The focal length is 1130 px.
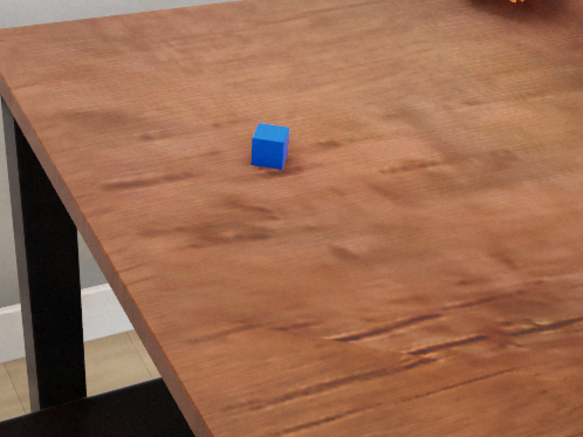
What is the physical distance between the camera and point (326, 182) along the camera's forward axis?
2.197ft

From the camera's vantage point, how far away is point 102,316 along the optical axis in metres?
1.67

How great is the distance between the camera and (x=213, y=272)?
0.59m

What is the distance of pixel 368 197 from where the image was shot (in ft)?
2.16

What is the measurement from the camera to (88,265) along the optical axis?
5.319 ft

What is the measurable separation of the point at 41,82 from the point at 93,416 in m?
0.30

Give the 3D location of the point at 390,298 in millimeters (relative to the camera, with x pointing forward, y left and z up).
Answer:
(579, -51, -41)

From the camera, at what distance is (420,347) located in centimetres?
54.8

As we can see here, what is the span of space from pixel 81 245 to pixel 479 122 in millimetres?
955

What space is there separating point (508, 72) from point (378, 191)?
0.20 m

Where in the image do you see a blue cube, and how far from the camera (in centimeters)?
(266, 137), 67.0 centimeters

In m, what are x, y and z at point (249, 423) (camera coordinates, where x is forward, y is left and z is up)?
(0.499, 0.018, -0.090)

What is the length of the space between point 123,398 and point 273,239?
36.5cm

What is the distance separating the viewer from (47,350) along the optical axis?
921 mm

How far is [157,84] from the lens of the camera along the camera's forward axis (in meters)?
0.76
